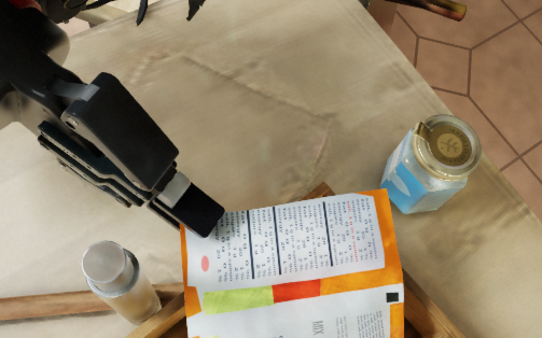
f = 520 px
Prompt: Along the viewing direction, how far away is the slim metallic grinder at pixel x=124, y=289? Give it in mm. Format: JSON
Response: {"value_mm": 254}

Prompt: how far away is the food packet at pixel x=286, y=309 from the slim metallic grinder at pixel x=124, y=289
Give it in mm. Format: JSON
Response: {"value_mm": 100}

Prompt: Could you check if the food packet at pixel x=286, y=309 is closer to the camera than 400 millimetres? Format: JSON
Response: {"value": true}

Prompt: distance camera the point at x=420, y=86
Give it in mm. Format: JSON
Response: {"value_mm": 478}

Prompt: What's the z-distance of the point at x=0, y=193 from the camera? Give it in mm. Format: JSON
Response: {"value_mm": 398}

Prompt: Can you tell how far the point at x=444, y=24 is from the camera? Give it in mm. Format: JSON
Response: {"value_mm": 1696}

